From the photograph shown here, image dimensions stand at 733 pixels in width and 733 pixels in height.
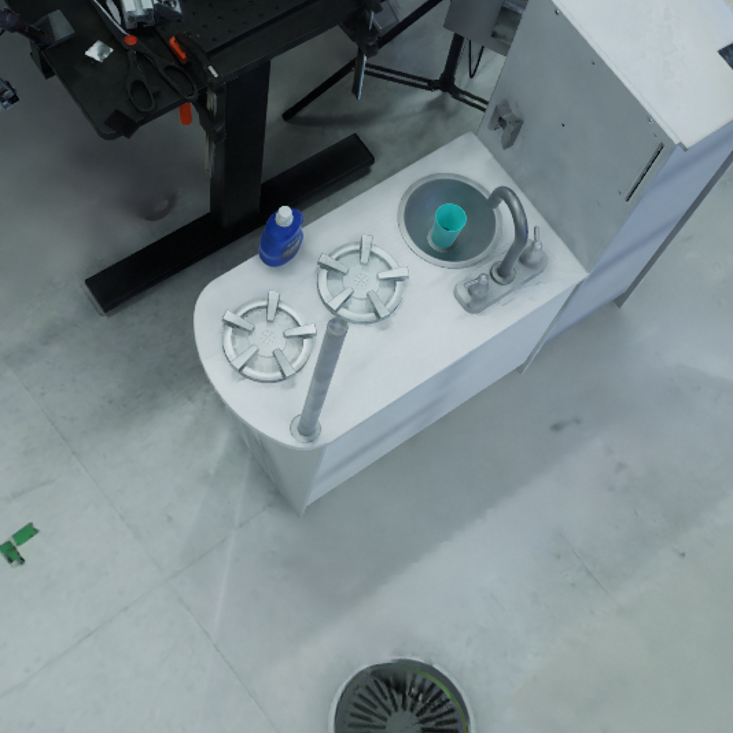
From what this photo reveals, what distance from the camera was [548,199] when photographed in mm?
1983

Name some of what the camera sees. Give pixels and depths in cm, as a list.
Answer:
- faucet spout (512, 256): 188.6 cm
- teal cup (441, 236): 201.1 cm
- blue bottle (283, 245): 186.6 cm
- black scissors (114, 24): 174.6 cm

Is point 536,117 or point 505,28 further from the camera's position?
point 505,28

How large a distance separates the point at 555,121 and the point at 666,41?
20.6cm

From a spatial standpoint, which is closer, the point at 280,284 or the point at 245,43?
the point at 245,43

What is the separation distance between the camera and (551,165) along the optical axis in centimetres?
192.3

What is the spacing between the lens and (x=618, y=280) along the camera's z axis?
2287mm

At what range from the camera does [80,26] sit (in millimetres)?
1747

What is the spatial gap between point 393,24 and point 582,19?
0.99 metres

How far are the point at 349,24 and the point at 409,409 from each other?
59.9 centimetres

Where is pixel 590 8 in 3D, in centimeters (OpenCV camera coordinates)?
(29.5, -47.0, 170.8)

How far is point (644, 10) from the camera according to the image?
67.66 inches

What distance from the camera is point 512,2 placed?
210.1 centimetres

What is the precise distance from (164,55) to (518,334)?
724mm

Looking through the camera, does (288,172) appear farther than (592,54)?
Yes

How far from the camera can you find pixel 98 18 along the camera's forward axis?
175.6 cm

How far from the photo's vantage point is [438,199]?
205.4cm

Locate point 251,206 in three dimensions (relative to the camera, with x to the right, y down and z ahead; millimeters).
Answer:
(-210, -293, 2364)
